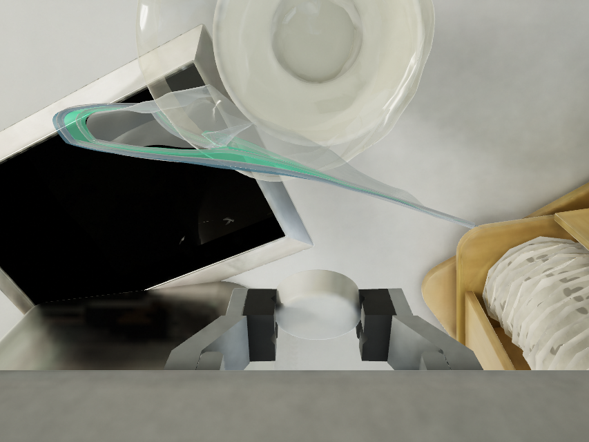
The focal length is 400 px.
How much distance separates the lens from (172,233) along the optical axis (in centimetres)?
57.6

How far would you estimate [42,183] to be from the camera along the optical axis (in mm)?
581

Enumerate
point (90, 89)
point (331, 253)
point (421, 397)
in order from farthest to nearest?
point (331, 253)
point (90, 89)
point (421, 397)

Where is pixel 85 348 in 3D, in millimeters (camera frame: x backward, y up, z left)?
(-314, -98, 161)

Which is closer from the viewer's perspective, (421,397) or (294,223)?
(421,397)

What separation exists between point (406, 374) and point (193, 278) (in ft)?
0.996

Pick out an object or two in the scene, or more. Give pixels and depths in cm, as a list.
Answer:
- white bottle cap (326, 306): 12.6 cm
- container (354, 44): 23.7 cm

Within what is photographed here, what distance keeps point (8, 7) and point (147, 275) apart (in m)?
0.240

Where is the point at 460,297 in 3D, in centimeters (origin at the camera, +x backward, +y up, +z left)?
(-33.3, -6.4, -13.9)

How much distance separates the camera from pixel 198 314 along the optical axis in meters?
0.326

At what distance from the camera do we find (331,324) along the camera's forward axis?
133 millimetres

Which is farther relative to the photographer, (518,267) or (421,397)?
(518,267)

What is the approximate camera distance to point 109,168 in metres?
0.542

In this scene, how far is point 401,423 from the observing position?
0.074 metres

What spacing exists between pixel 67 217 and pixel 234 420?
2.030ft

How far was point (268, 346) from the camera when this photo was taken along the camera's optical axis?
4.92 inches

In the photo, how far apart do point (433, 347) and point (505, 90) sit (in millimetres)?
241

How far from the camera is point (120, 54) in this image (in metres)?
0.283
